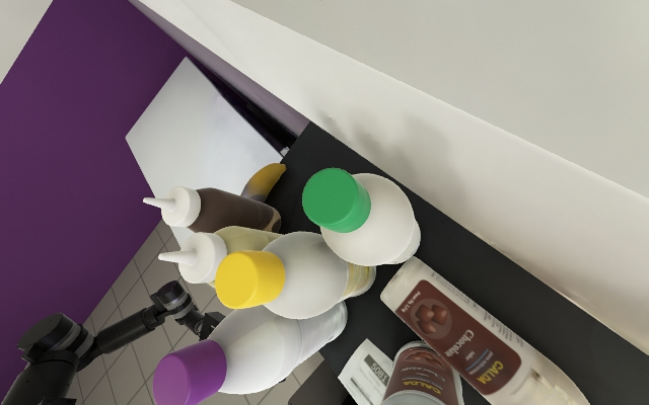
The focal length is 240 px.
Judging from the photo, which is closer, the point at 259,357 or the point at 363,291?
the point at 259,357

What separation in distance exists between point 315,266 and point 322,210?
7.2cm

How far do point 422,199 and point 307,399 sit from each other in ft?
4.503

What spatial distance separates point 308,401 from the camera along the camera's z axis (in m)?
1.252

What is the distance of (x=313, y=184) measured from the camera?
0.480 feet

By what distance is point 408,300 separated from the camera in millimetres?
277

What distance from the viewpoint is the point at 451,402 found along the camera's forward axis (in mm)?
201

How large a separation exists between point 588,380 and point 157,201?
19.44 inches

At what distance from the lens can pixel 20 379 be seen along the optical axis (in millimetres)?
569

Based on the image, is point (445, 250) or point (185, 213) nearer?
point (185, 213)

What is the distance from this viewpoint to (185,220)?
27.8 centimetres

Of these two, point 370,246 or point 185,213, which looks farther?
point 185,213

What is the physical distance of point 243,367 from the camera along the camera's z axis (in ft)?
0.613

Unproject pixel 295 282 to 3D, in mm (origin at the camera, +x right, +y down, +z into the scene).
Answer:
(-21, 60, 181)

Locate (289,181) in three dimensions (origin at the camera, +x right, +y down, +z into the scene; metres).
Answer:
(-0.066, -0.039, 0.461)

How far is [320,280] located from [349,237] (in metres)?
0.050

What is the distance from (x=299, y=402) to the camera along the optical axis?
1.268 m
